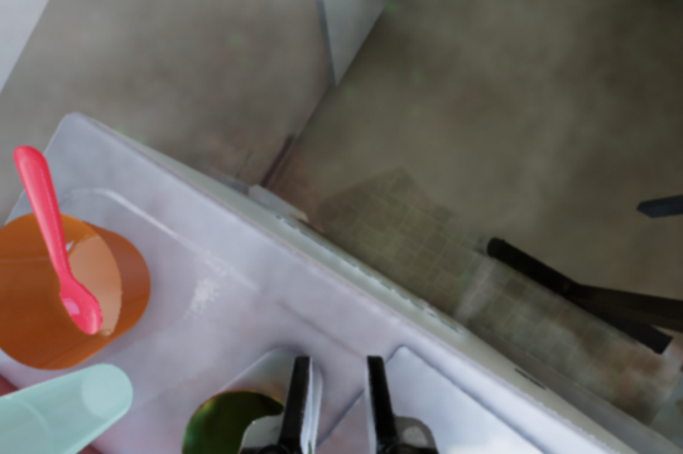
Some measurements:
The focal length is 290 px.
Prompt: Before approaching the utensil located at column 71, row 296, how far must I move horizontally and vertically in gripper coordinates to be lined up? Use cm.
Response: 22.7 centimetres left / 3.8 centimetres down.

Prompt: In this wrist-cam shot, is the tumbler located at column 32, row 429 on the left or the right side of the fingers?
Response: Left.

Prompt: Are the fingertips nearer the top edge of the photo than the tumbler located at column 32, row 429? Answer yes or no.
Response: Yes.

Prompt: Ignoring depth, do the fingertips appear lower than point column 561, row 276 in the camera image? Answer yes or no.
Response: Yes.

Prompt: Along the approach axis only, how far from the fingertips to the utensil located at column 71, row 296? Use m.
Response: Roughly 0.117 metres.

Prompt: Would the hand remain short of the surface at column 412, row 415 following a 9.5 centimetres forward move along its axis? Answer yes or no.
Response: No.

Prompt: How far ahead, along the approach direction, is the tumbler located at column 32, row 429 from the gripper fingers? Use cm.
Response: Roughly 2.3 centimetres.

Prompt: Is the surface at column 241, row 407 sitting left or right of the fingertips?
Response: Left.

